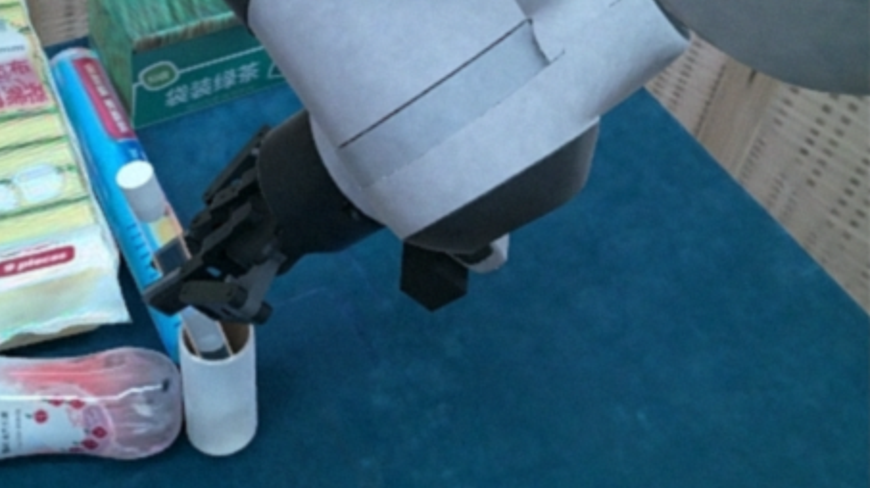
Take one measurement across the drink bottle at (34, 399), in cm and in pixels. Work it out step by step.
Physical span ≈ 5.7 cm
Edges: (33, 359), (36, 453)
Span in the image = sqrt((36 - 33)^2 + (453 - 359)^2) = 94 px
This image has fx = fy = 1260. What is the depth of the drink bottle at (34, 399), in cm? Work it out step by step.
Depth = focal length * physical span / span in the image = 1260 * 5.7 / 94 = 76.4 cm
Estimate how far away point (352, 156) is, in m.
0.498
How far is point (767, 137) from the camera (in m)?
1.444
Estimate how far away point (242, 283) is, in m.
0.658
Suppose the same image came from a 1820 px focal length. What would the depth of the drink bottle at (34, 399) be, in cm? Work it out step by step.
Depth = focal length * physical span / span in the image = 1820 * 5.7 / 94 = 110.4 cm
